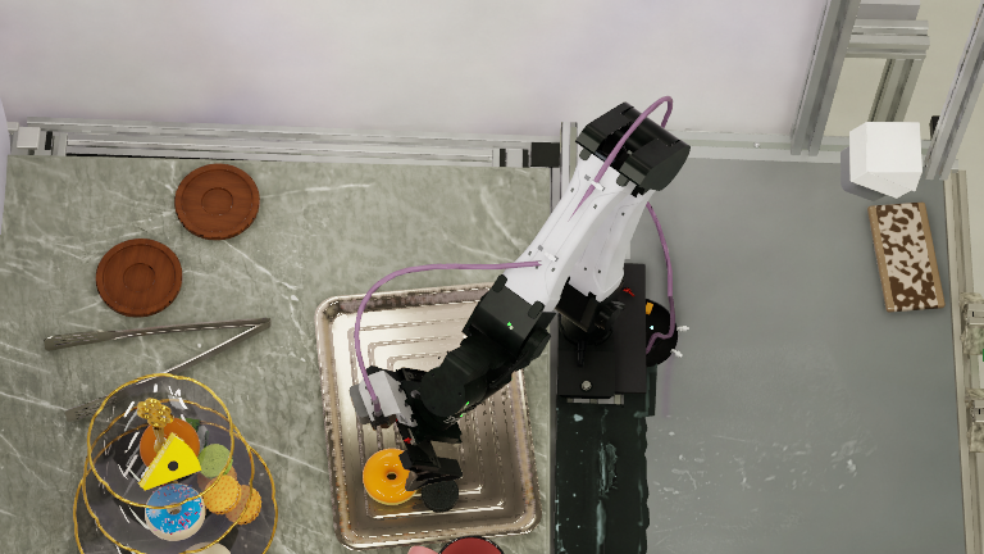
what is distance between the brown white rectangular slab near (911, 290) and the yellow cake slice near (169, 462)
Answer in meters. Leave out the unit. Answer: 1.00
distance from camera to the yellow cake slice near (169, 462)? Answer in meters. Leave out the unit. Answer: 2.87
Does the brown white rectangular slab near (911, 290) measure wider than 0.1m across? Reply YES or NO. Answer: NO.
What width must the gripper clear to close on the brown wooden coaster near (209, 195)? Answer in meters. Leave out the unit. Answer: 0.11
